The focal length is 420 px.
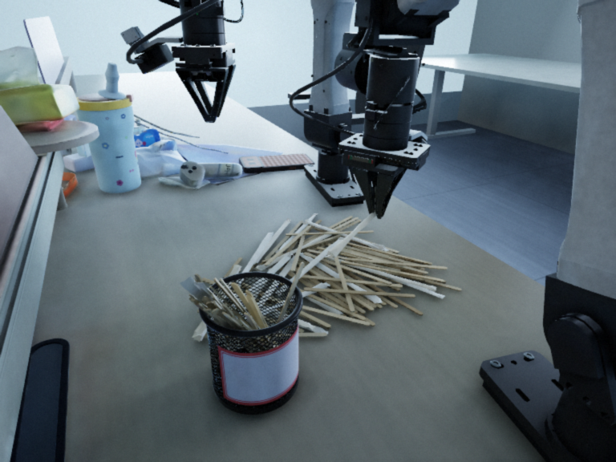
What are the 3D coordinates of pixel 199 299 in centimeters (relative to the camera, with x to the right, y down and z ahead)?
(-8.9, 5.6, 34.2)

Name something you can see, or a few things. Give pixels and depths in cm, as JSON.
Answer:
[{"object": "wrapped stick", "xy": [345, 241], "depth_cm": 49.6}, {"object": "black mesh pen cup", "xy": [245, 377], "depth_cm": 35.3}, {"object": "white rounded gadget", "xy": [193, 172], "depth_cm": 85.5}, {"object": "blue tumbler", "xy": [119, 127], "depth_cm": 77.5}, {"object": "phone", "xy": [273, 165], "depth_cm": 94.9}]

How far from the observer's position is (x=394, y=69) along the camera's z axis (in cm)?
46.3

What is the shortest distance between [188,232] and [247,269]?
16.8cm

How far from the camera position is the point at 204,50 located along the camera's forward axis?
531 mm

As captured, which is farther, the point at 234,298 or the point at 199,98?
the point at 199,98

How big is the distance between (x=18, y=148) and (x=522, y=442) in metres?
0.632

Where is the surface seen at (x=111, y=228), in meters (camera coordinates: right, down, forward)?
(-0.326, -0.005, 0.697)

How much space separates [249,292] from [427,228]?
0.460 metres

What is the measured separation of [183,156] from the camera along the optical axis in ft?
3.399

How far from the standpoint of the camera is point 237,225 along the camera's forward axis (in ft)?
2.328

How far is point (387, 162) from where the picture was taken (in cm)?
52.8

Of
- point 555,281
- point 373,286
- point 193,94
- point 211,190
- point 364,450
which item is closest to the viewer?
point 555,281

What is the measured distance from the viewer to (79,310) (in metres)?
0.504

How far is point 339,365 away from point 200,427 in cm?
14.6

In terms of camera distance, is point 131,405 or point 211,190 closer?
point 131,405

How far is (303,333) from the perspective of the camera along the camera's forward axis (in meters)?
0.465

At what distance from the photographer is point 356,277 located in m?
0.570
